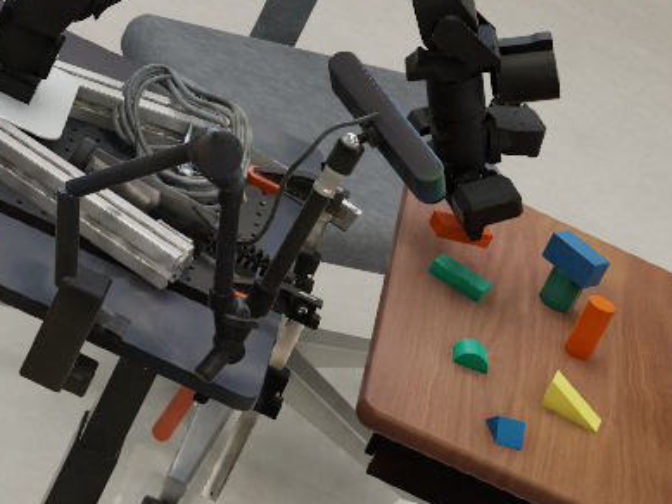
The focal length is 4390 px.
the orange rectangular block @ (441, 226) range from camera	14.4 ft
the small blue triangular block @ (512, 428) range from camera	13.6 ft
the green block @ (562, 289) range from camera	14.5 ft
